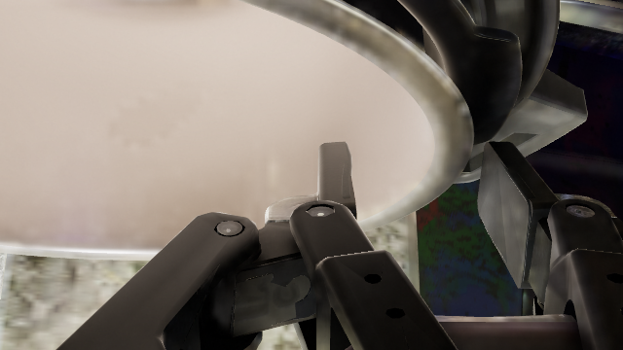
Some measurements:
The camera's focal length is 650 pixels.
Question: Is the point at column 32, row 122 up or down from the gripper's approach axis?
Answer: The gripper should go down.

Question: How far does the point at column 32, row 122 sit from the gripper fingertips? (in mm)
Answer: Around 161 mm, I'd say.

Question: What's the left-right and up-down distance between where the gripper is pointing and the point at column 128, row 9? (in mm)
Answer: It needs 104 mm left and 17 mm up.

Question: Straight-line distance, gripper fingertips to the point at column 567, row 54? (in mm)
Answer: That's about 251 mm.

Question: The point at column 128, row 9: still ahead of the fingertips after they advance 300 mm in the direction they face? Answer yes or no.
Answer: No.

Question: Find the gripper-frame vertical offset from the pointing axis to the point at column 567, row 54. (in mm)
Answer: Move the gripper 26 mm down.

